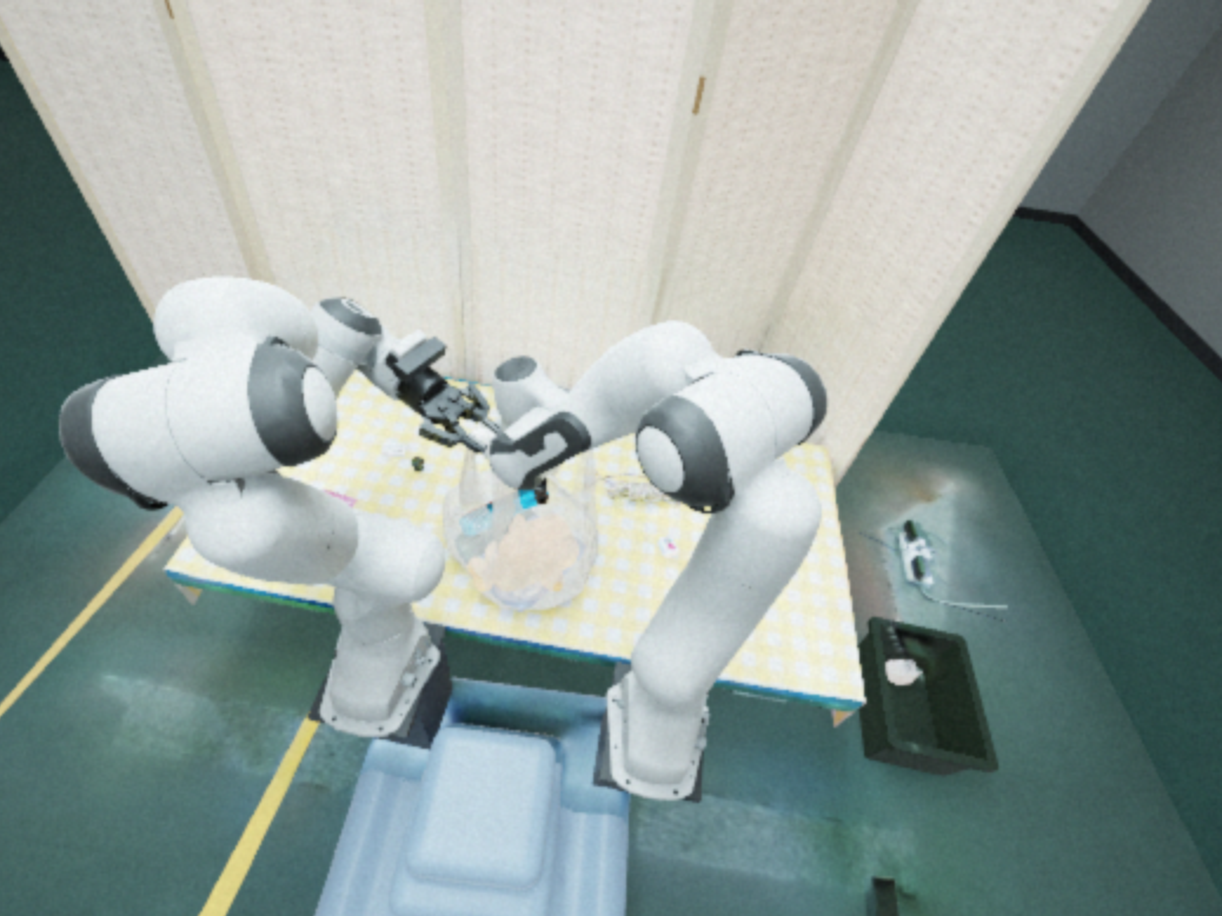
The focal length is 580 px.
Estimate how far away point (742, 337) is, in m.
1.679
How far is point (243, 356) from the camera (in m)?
0.498
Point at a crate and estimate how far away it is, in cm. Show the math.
Position in the image: (910, 728)
Edges: (925, 626), (929, 772)
Size in the image = √((929 - 925)² + (772 - 626)²) = 146 px
True size ≈ 41.5 cm
Distance = focal length · true size / size in the image = 580 · 41.5 / 146 = 164.9 cm
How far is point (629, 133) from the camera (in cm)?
108.6
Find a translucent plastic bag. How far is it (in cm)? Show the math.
Position in the image: (549, 545)
Edges: (443, 528), (598, 528)
Size in the image = 598 - 443 = 155 px
True size ≈ 31.0 cm
Distance = focal length · true size / size in the image = 580 · 31.0 / 155 = 116.0 cm
